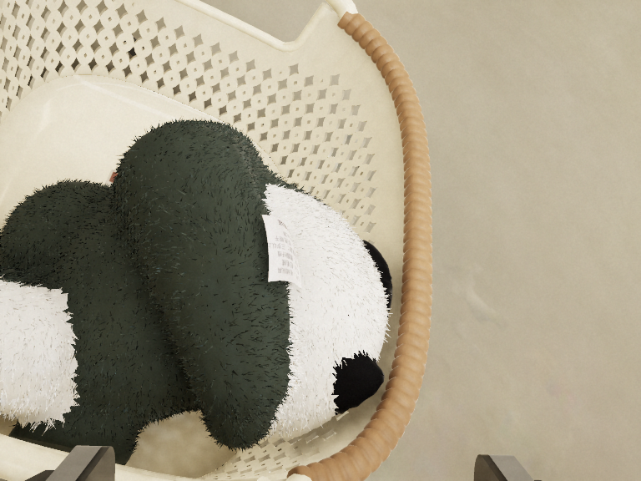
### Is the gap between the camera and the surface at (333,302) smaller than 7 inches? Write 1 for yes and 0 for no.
0

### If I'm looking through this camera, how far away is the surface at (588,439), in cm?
48.6 centimeters

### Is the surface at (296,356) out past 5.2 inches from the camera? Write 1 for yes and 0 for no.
1

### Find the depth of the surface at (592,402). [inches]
19.9 inches

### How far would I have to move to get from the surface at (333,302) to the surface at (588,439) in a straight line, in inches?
11.8 inches

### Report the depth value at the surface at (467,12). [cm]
70.8 centimeters

